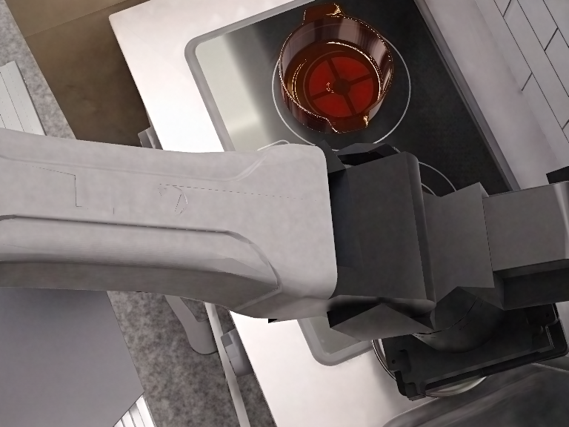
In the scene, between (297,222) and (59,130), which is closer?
(297,222)

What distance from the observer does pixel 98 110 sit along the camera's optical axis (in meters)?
1.026

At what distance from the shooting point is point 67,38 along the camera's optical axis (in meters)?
0.858

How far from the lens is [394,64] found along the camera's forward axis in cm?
82.1

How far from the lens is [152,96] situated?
0.815m

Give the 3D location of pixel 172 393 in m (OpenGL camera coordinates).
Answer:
(-0.153, -0.244, -1.425)

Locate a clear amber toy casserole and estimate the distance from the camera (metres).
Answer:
(324,55), 0.820 metres

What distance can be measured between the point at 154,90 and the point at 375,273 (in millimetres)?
426

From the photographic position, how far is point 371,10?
834 mm

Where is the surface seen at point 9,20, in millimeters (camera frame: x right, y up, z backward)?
(-415, 291, -1578)

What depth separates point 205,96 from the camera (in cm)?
81.1

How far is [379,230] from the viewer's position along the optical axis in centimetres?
44.0

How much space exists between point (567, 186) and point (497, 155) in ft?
1.104

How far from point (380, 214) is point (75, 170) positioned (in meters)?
0.136

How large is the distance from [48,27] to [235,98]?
0.161 metres

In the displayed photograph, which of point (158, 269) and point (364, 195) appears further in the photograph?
point (364, 195)

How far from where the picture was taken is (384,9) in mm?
834

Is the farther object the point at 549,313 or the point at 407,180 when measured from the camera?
the point at 549,313
